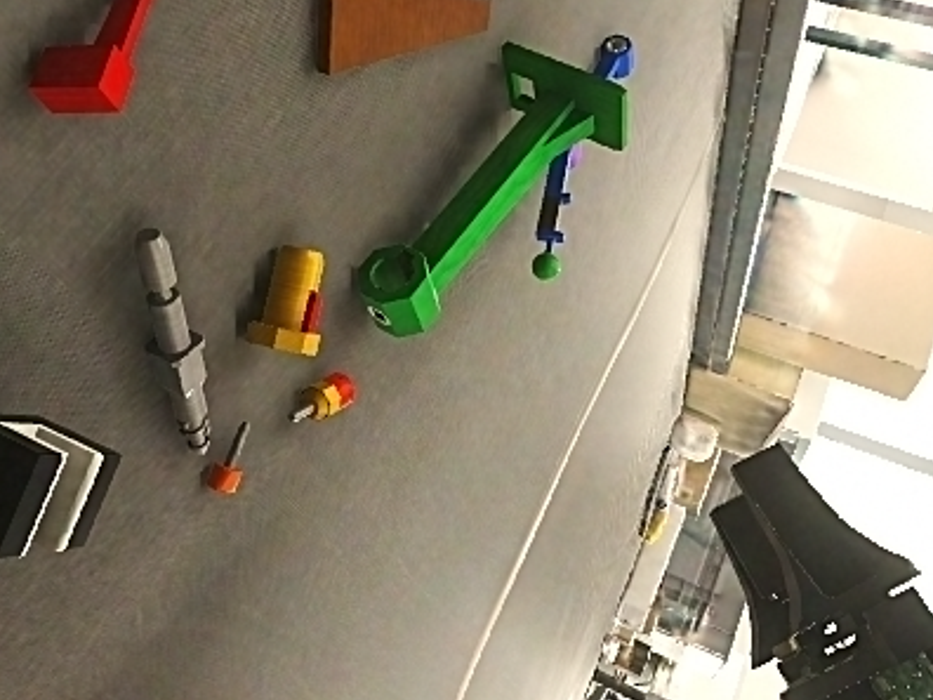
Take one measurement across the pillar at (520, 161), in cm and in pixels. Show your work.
Actual size ~ 16.8 cm
Edge pixels: (409, 334), (581, 68)
Size in the image = sqrt((581 - 409)**2 + (334 - 68)**2) = 317 px
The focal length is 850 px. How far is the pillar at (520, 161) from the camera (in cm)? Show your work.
Distance = focal length * actual size / size in the image = 850 * 16.8 / 317 = 45.0 cm
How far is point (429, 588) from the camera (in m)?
0.662
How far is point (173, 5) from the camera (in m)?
0.253
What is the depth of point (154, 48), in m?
0.251
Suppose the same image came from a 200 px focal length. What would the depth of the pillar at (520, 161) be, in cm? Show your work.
Distance = focal length * actual size / size in the image = 200 * 16.8 / 317 = 10.6 cm
